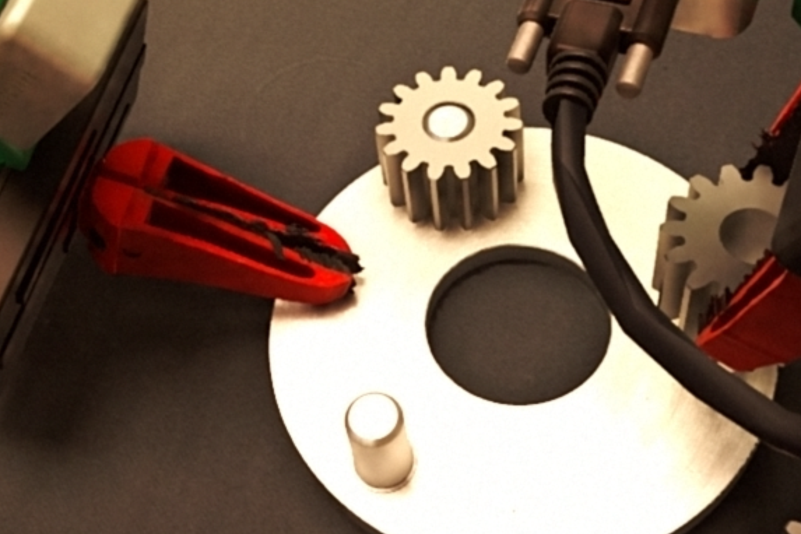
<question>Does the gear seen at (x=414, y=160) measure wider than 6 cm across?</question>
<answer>no</answer>
